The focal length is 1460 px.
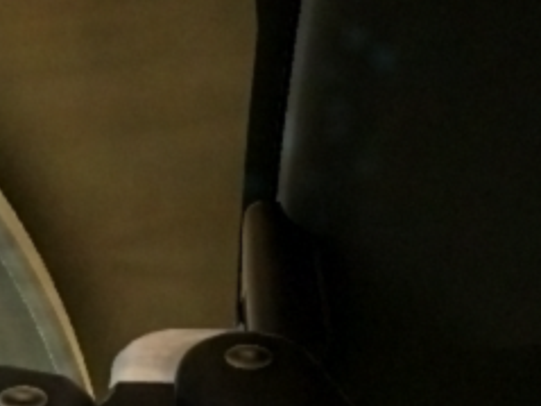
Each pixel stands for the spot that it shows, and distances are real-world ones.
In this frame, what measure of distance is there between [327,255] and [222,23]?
0.07 metres

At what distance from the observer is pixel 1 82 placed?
0.22 meters

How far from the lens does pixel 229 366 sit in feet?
0.39

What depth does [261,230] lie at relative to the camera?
152 millimetres

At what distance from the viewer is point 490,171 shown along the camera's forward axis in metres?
0.14

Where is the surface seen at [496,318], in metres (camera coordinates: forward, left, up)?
(0.154, -0.024, -0.012)

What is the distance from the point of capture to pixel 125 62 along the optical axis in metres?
0.22

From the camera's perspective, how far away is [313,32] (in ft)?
0.47

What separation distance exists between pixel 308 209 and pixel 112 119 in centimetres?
7.6

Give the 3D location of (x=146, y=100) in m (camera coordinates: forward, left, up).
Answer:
(0.220, 0.019, 0.015)

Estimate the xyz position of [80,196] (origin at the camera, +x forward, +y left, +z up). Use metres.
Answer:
(0.228, 0.030, 0.001)

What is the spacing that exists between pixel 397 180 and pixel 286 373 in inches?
1.31

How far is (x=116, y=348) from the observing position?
0.801 feet

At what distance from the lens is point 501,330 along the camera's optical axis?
0.509 feet

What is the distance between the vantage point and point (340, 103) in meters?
0.14
